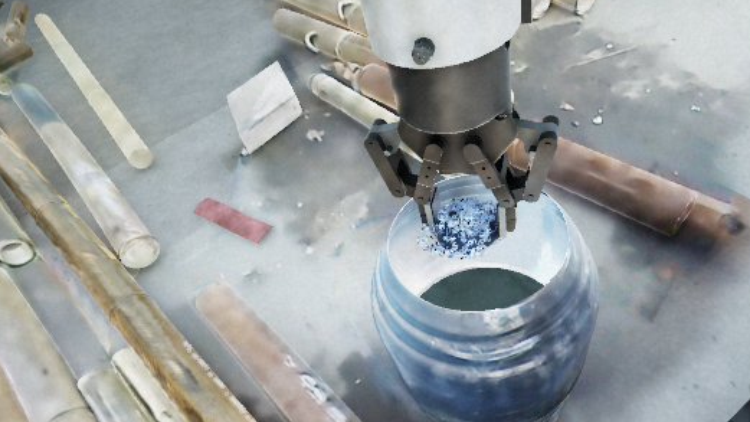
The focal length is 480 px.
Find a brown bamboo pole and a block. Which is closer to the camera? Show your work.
Brown bamboo pole: at (137, 319), depth ≈ 82.1 cm
Block: at (264, 97), depth ≈ 119.3 cm
Depths: 82.1 < 119.3
Closer to the camera: brown bamboo pole
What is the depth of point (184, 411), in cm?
70.8
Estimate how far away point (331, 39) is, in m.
1.301
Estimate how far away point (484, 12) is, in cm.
23.6
